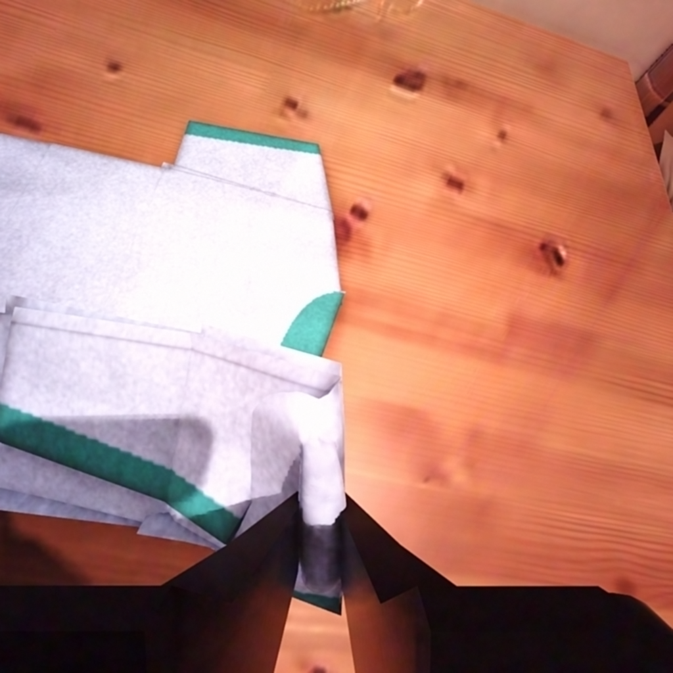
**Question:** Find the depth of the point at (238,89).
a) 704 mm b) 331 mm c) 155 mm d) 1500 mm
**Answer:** b

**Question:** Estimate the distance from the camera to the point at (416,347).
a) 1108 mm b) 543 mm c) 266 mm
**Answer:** c

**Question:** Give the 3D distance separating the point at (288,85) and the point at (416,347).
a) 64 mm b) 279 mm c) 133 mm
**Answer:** b

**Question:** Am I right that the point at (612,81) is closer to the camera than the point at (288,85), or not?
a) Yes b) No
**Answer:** b

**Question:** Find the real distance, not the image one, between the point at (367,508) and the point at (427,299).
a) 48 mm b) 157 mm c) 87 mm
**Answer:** b

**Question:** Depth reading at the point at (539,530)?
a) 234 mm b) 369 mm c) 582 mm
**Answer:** a

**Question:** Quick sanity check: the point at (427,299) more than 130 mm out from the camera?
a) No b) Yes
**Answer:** b

